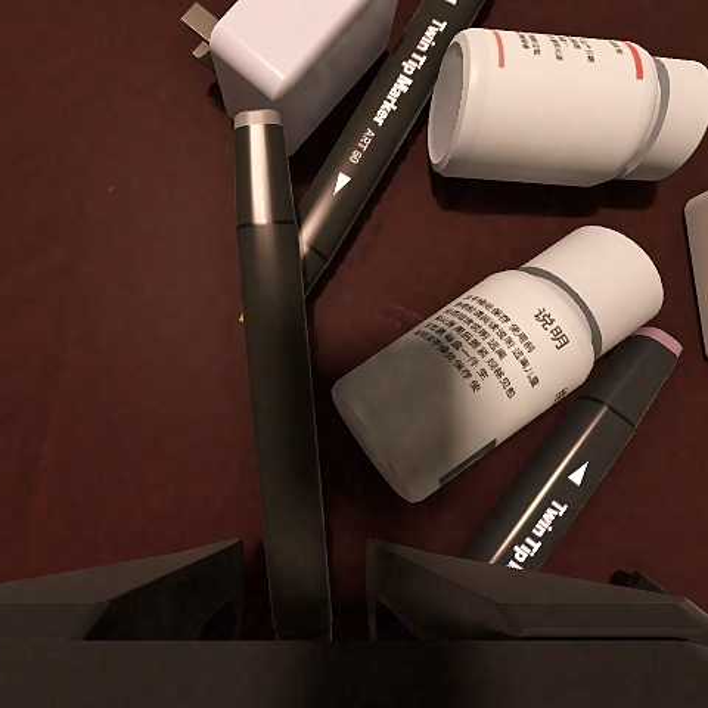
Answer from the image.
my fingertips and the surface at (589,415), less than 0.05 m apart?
Nope

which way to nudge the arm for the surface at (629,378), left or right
Right

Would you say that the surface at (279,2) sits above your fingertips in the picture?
Yep

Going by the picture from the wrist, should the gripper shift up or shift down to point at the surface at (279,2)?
Up

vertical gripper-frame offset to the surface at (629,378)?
0.041 m up

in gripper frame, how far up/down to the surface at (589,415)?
0.032 m up

